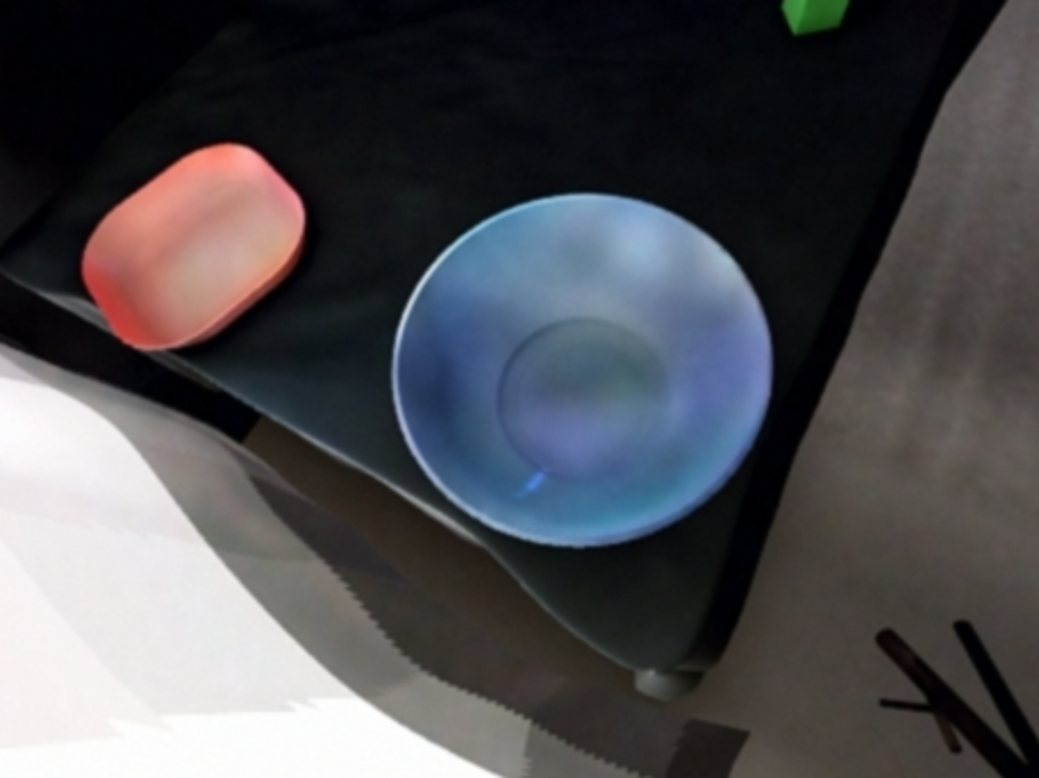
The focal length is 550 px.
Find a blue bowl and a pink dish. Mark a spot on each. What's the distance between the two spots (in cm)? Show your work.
Blue bowl: at (580, 346), depth ≈ 29.1 cm
Pink dish: at (248, 214), depth ≈ 37.3 cm
Gap in the image plane ≈ 23.2 cm
Depth gap = 37.3 − 29.1 = 8.2 cm
Total distance = √(gap in the image plane² + depth gap²) = √(23.2² + 8.2²) = 24.6 cm
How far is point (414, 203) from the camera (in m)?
0.357
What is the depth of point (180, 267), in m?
0.363
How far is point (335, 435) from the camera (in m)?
0.300
